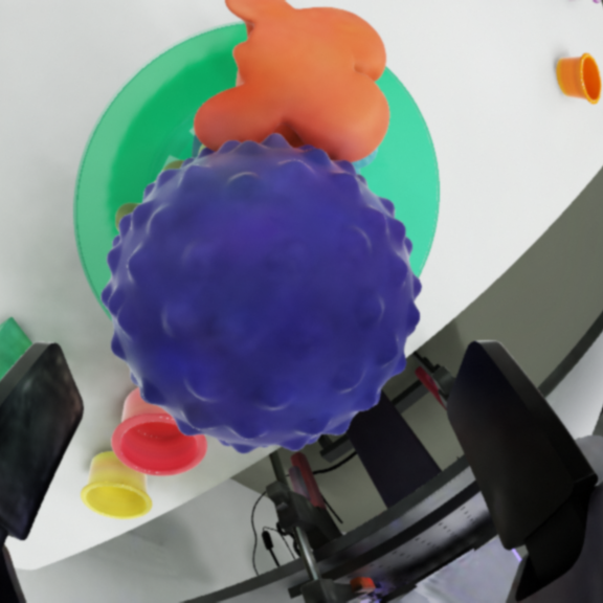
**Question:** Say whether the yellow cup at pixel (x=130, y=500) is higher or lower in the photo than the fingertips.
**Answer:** lower

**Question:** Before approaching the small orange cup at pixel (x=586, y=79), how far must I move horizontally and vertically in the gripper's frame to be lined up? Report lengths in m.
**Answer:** right by 0.315m / up by 0.153m

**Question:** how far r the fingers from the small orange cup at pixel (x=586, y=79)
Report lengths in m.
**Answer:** approximately 0.408m

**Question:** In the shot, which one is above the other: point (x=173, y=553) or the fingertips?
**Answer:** the fingertips

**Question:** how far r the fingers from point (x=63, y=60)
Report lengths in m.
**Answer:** approximately 0.196m

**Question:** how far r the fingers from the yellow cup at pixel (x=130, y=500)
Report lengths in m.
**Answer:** approximately 0.290m

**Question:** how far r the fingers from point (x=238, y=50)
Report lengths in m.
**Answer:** approximately 0.080m

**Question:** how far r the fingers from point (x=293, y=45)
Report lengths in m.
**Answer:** approximately 0.082m

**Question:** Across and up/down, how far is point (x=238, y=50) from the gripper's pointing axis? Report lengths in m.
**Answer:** left by 0.008m / up by 0.071m

